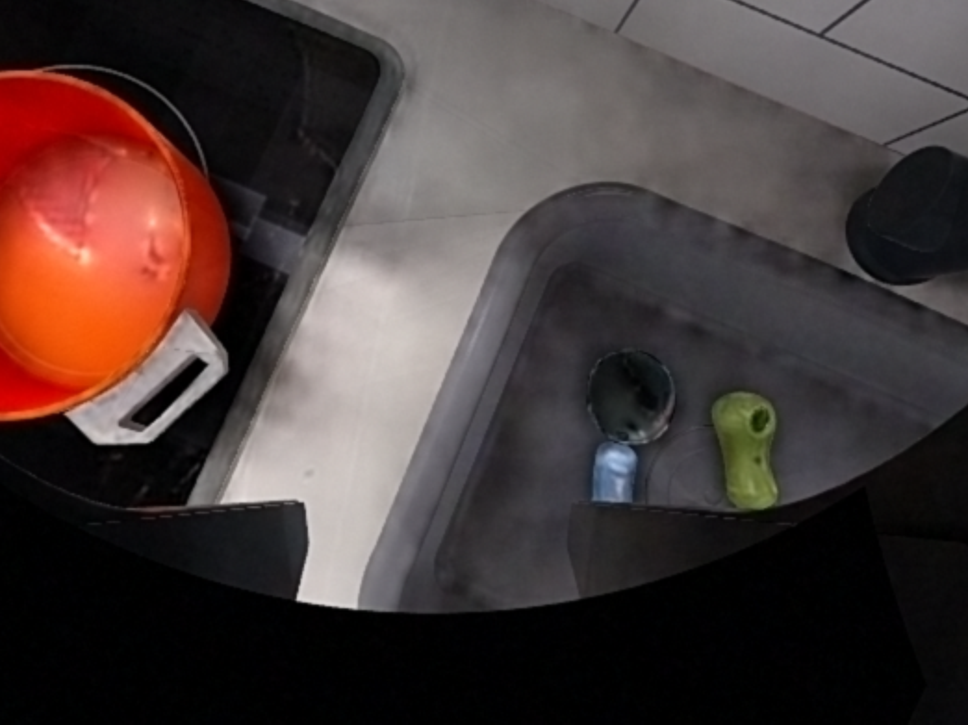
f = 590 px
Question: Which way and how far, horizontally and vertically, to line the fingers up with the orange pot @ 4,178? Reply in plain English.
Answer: 0.128m to the left and 0.050m up should do it.

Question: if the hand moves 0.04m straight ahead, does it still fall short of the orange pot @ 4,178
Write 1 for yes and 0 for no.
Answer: 1

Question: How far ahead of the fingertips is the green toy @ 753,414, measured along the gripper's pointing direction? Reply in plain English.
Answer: Roughly 0.098m.

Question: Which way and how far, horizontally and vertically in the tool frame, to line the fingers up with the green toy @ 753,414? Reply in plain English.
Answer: Aligning the claw with the green toy @ 753,414 in the end effector's frame takes 0.121m to the right and 0.045m down.

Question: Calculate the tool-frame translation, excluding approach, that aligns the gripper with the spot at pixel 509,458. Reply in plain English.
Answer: The alignment correction needed for the spot at pixel 509,458 in the end effector's frame is 0.030m to the right and 0.070m down.

